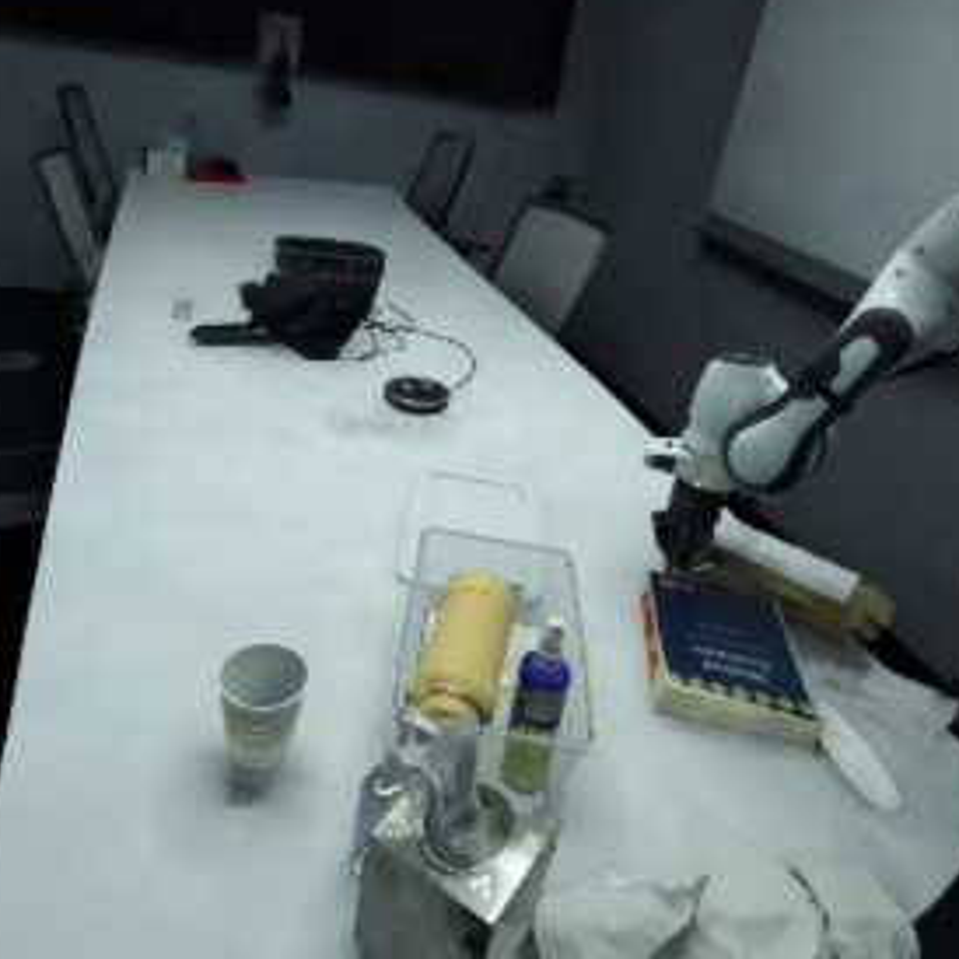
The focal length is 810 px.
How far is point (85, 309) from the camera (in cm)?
203.5
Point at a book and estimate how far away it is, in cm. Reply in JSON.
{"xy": [729, 677], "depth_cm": 97.4}
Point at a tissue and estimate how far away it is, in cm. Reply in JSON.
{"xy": [456, 771], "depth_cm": 62.8}
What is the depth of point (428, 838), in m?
0.611
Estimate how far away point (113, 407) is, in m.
1.446
